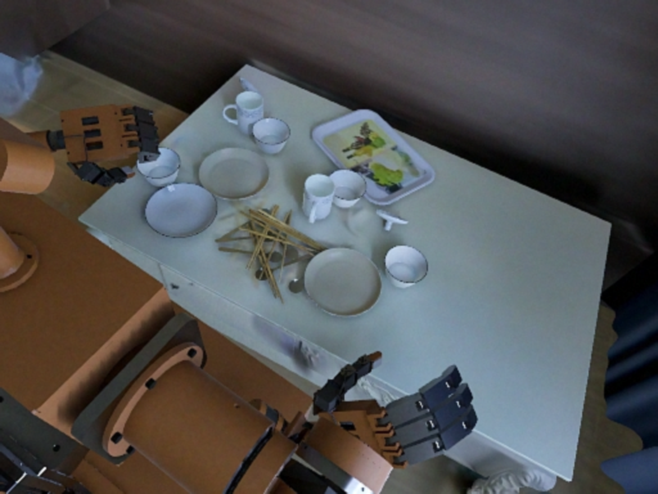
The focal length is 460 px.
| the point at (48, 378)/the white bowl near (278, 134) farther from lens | the white bowl near (278, 134) |
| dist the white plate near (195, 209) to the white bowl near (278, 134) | 36 cm |
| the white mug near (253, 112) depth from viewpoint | 134 cm |
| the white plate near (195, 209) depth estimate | 123 cm |
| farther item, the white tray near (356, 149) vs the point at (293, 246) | the white tray near (356, 149) |
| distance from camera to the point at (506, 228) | 133 cm |
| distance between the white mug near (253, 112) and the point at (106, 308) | 99 cm |
